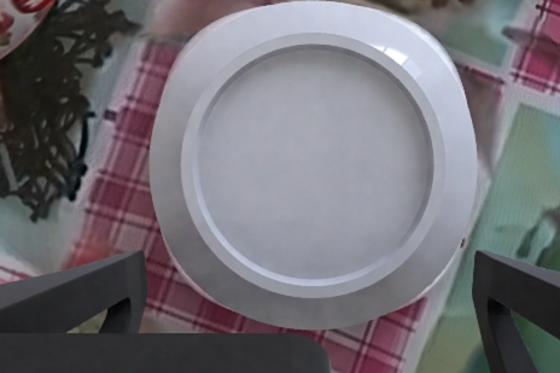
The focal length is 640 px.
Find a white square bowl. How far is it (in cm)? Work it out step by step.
Pixel: (355, 118)
Endpoints: (149, 165), (477, 165)
Apparent span = 477 − 149 = 328 px
Actual span ≈ 8.8 cm
Depth = focal length × actual span ÷ apparent span = 640 × 8.8 ÷ 328 = 17.2 cm
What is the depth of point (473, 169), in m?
0.172
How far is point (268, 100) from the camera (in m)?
0.167
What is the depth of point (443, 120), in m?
0.169
